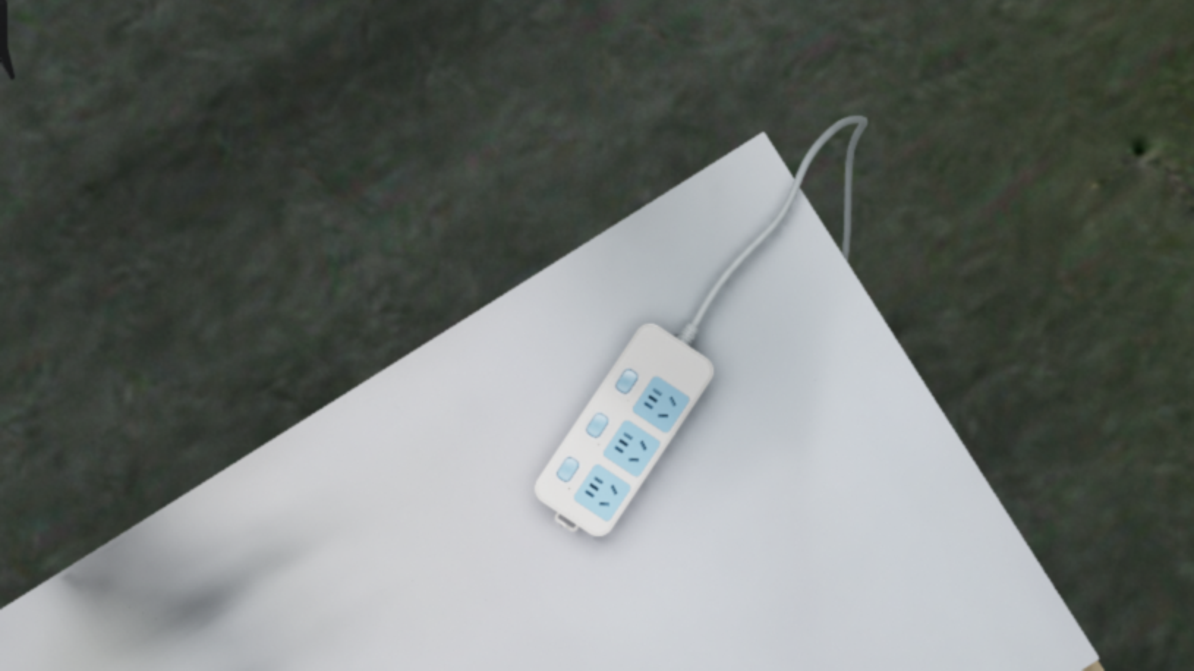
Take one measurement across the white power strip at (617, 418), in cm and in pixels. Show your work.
Physical size ≈ 7.0 cm
Opposite edges: (590, 400), (664, 449)
Apparent size = √((664 − 590)² + (449 − 400)²) = 89 px
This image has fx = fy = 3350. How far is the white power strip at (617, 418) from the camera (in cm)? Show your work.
Distance from the camera = focal length × physical size ÷ apparent size = 3350 × 7.0 ÷ 89 = 263.5 cm
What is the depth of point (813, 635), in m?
2.669
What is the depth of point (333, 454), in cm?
266.8
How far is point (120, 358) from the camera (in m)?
3.382
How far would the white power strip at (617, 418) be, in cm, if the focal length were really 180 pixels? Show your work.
Distance from the camera = focal length × physical size ÷ apparent size = 180 × 7.0 ÷ 89 = 14.2 cm
